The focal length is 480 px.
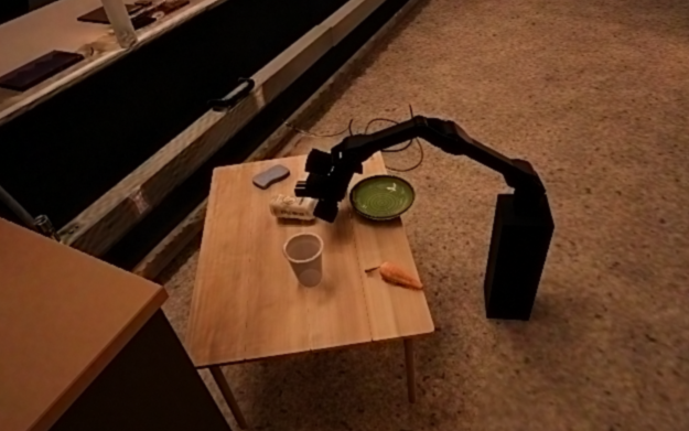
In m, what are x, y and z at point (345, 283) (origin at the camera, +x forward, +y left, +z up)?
(1.257, -0.003, -0.180)

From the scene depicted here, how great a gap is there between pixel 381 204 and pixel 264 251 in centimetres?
38.4

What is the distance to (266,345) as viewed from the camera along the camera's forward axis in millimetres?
1139

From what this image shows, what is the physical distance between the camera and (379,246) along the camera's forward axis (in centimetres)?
134.5

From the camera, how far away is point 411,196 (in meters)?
1.444

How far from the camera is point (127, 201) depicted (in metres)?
1.636

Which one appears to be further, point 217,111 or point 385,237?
point 217,111

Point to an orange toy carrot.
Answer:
(387, 271)

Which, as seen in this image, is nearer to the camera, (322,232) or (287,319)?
(287,319)

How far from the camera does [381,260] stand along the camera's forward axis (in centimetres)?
130.5

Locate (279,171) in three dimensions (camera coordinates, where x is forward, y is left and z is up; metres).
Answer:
(1.624, 0.221, 0.150)

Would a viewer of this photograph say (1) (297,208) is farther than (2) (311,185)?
Yes

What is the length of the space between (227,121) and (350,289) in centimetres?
109.1

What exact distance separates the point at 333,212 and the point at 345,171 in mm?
119

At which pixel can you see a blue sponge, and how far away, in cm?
[275, 174], 161.2 cm

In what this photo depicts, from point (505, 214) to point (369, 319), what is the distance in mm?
533

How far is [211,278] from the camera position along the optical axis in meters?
1.316

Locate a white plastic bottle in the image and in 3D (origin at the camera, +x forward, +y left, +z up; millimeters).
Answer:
[284, 209], at (1419, 177, 16)

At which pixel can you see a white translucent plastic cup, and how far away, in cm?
(302, 245), 125.3 cm

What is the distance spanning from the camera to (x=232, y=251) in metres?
1.385

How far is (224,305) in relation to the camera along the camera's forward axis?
1.241 metres

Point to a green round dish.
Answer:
[396,190]
